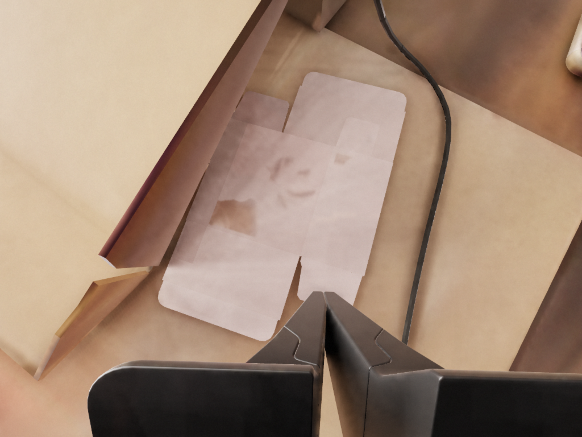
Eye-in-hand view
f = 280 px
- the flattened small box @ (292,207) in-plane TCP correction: left 0.014 m, then up 0.022 m
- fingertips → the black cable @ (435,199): 0.124 m
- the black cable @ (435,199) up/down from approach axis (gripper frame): up 0.028 m
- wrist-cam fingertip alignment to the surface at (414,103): right 0.077 m, then up 0.095 m
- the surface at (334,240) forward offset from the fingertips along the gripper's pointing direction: 0.079 m
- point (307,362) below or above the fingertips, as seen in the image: below
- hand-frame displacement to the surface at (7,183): left 0.215 m, then up 0.038 m, then forward 0.091 m
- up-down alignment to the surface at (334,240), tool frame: up 0.002 m
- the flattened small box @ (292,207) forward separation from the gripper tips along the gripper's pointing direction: 0.088 m
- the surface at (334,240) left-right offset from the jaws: right 0.014 m
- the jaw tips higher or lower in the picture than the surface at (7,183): lower
